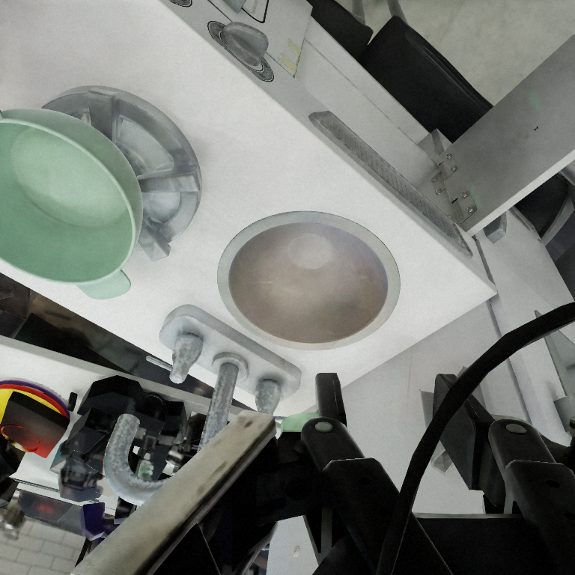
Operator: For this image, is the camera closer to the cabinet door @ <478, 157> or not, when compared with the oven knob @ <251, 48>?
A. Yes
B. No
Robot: B.
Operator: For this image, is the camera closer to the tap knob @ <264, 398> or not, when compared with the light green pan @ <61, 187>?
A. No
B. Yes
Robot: A.
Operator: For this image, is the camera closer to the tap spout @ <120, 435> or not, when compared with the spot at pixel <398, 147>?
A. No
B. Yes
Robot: B.
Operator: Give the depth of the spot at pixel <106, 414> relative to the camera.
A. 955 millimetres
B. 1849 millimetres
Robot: A.
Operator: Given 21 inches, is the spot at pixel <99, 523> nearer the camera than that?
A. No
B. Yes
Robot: A.
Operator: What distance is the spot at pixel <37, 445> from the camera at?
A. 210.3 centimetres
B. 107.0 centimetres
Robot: B.
